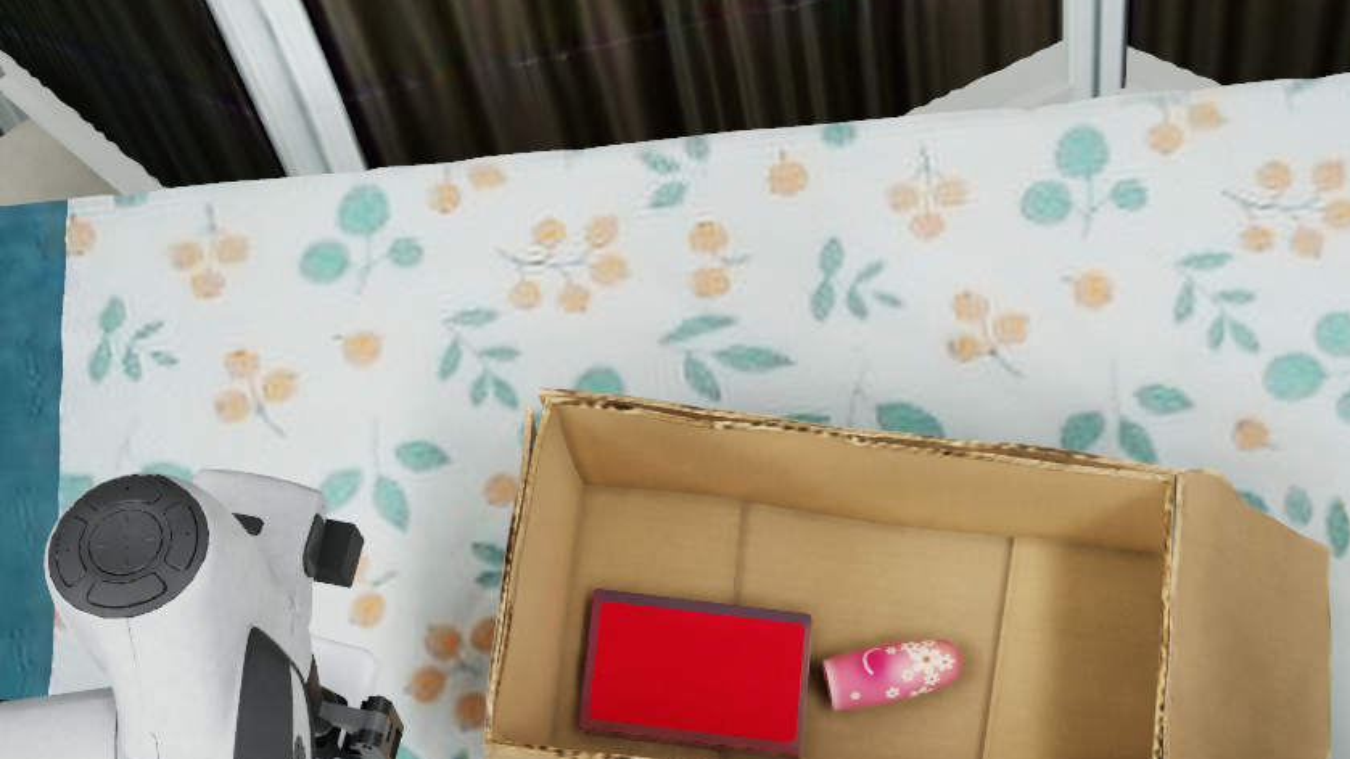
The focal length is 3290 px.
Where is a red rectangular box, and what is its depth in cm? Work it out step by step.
Location: (739, 706)
Opposite edges: (585, 661), (807, 687)
Size in the image = sqrt((807 - 585)^2 + (687 - 661)^2) = 224 px
Real size: about 12.8 cm
Depth = focal length * real size / size in the image = 3290 * 12.8 / 224 = 188.0 cm
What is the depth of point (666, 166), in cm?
201.9
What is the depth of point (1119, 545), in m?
1.892
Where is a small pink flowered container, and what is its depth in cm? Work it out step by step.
Location: (871, 666)
Opposite edges: (825, 685), (961, 658)
Size in the image = sqrt((961 - 825)^2 + (685 - 658)^2) = 139 px
Real size: about 7.9 cm
Depth = focal length * real size / size in the image = 3290 * 7.9 / 139 = 187.0 cm
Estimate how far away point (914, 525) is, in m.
1.906
